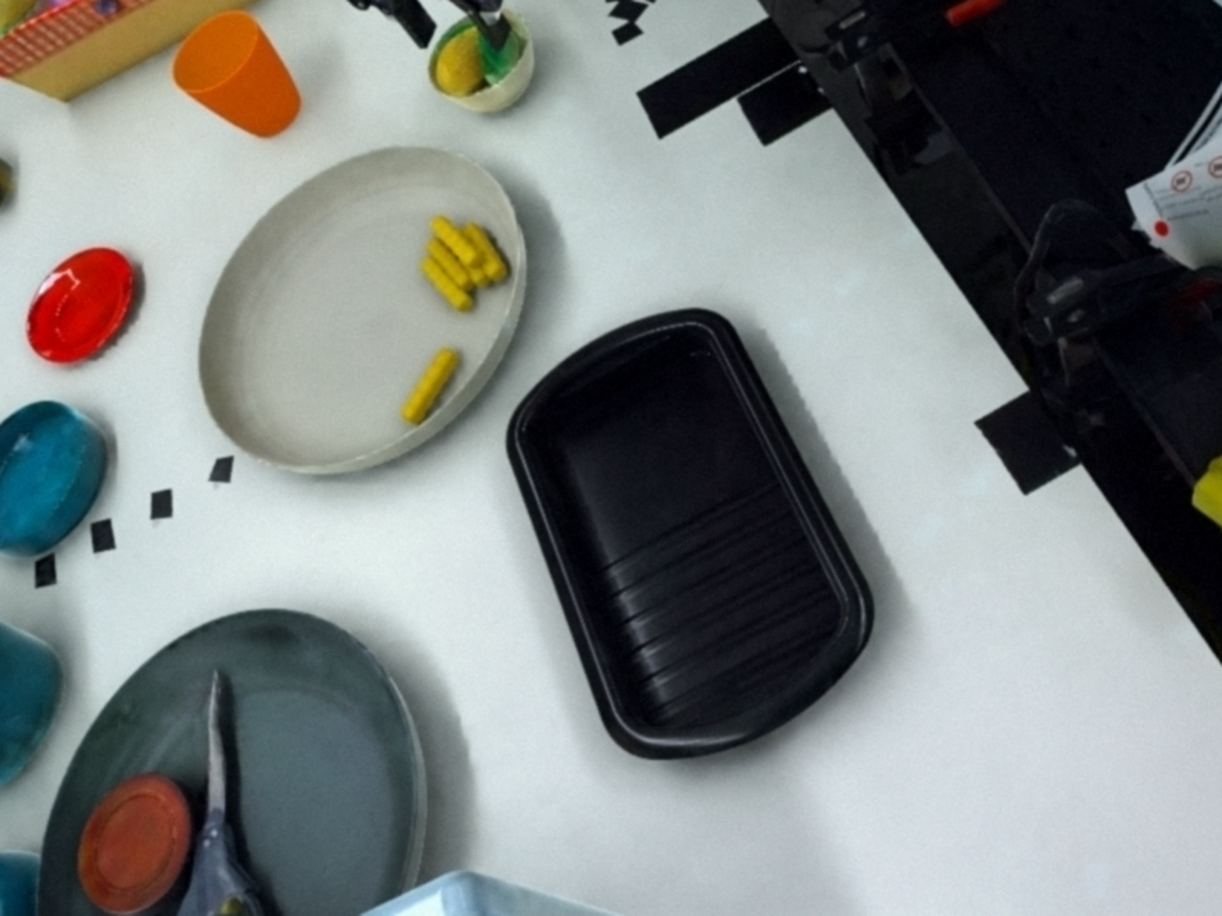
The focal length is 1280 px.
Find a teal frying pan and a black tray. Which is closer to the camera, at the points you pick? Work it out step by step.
Teal frying pan: pixel (13, 505), depth ≈ 94.1 cm
Black tray: pixel (708, 513), depth ≈ 72.3 cm
Depths: 72.3 < 94.1
Closer: black tray
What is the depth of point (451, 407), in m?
0.795
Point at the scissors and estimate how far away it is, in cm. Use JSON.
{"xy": [213, 846], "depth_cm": 72.7}
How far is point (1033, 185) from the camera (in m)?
0.705
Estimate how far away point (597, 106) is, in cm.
91.0
